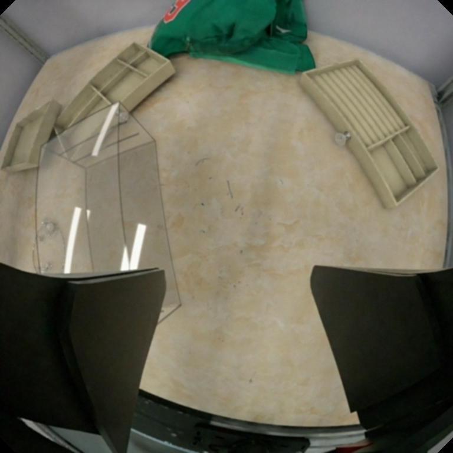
- How far are you from the beige jewelry tray at <390, 167>? Measure from the fingertips. (Unit: meters) Round it. Use a full sentence.
- The beige jewelry tray at <390, 167> is located 0.29 m from the end effector's fingertips.
- In the direction the fingers point, how far is point <407, 254> ahead of the jaws, in meters? Round it. Use a full sentence.
- Along where the gripper points, the separation between its tips and point <407, 254> is 0.09 m.
- Robot, is point <288, 179> under 0.46 m from your finger tips? (yes/no)
- Yes.
- Tell me how far into the scene point <296, 262> sits, measured from the camera. (Unit: meters) Round it. Use a full sentence.
- By my estimate, point <296, 262> is 0.25 m from the camera.
- Checking alignment with point <296, 262>: does the arm go left or right? Use a full sentence.
- To reach point <296, 262>, the hand has to go right.
